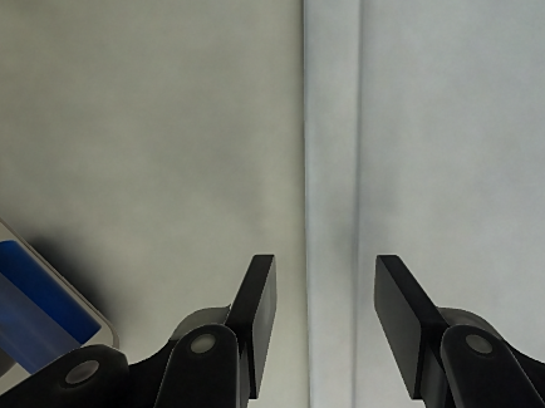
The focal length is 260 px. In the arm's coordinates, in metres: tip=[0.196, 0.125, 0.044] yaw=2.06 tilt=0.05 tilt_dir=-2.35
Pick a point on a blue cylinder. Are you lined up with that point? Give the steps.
Blue cylinder: at (65, 311)
Where the gripper would land: (322, 245)
Error right in the image ~ -0.125 m
Error up in the image ~ -0.033 m
Image right, in the arm's axes = (cos(yaw), sin(yaw)) = (cos(2.06), sin(2.06)) = (-0.470, 0.883)
Image up, in the arm's axes = (-sin(yaw), cos(yaw)) = (-0.883, -0.470)
Move = error right * image right + error up * image up = -0.125 * (-0.470, 0.883) + (-0.033) * (-0.883, -0.470) = (0.088, -0.095) m
Goal = tip + move = (0.196, 0.125) + (0.088, -0.095) = (0.284, 0.030) m
Length of the move = sqrt(0.088**2 + (-0.095)**2) = 0.129 m
Lined up (within 0.02 m)? 0.129 >= 0.02, so no
